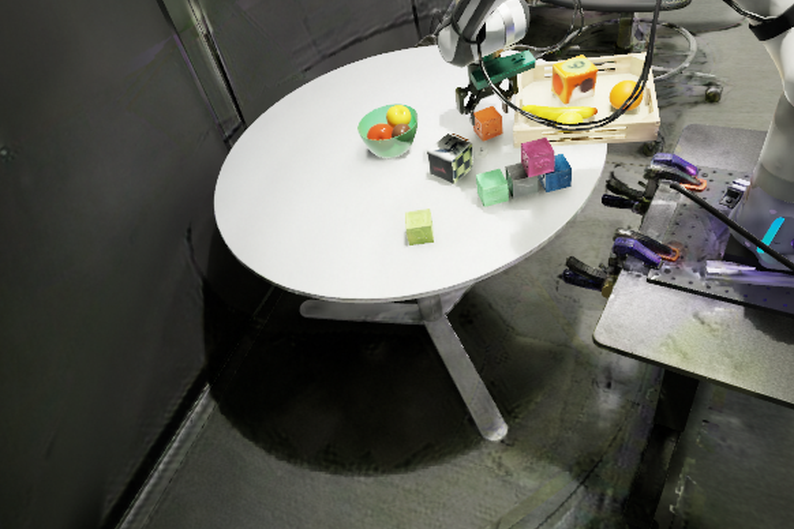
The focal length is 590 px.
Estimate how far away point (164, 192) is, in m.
1.72
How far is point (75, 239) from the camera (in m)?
1.48
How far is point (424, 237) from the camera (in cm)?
126.7
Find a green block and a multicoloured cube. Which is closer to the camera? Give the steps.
Green block: pixel (493, 191), depth ≈ 127.7 cm
Multicoloured cube: pixel (575, 72), depth ≈ 140.6 cm
Depths: 127.7 < 140.6
Answer: green block
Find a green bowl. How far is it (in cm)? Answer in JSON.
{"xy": [397, 146], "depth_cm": 145.0}
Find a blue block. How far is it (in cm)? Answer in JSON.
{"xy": [550, 177], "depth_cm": 125.7}
